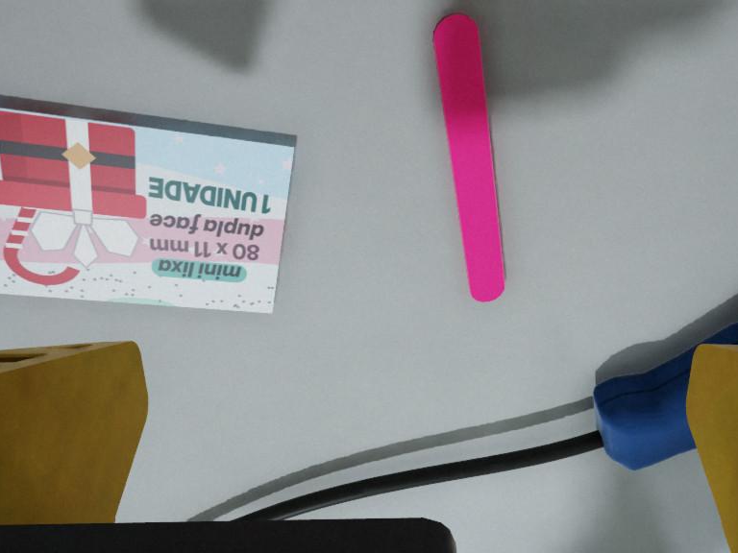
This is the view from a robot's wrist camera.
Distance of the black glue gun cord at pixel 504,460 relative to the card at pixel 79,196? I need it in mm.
149 mm.
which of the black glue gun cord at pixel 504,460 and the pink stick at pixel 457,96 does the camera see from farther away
The black glue gun cord.
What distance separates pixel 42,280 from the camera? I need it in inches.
6.9 in.
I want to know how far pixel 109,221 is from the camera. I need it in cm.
16.6 cm.
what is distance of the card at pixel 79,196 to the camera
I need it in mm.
162 mm.
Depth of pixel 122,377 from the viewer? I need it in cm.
11.5 cm.
